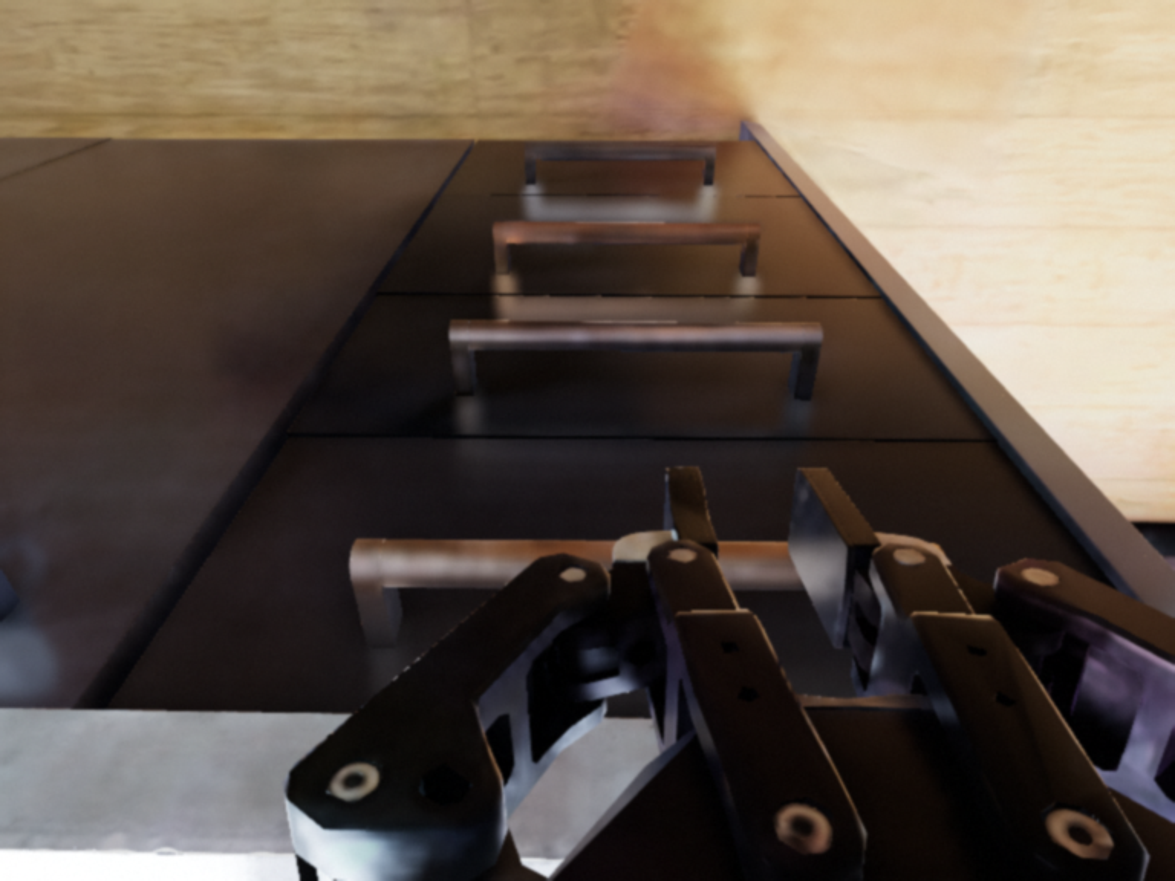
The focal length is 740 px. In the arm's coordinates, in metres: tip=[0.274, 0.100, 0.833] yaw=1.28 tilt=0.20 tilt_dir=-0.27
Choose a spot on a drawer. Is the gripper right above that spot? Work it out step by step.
Drawer: pixel (606, 260)
Where the gripper would land: (629, 59)
Gap right in the picture ≈ -0.030 m
Gap up in the picture ≈ -0.070 m
Picture right, in the arm's axes = (cos(yaw), sin(yaw)) = (cos(1.28), sin(1.28)) = (0.287, 0.958)
Picture up, in the arm's axes = (-sin(yaw), cos(yaw)) = (-0.958, 0.287)
Move = gap right × picture right + gap up × picture up = -0.030 × (0.287, 0.958) + (-0.070) × (-0.958, 0.287) = (0.058, -0.049) m
Target = tip + move = (0.274, 0.100) + (0.058, -0.049) = (0.332, 0.051) m
Distance to move = √(0.058² + (-0.049)²) = 0.076 m
Lined up (within 0.02 m)? 0.076 ≥ 0.02, so no
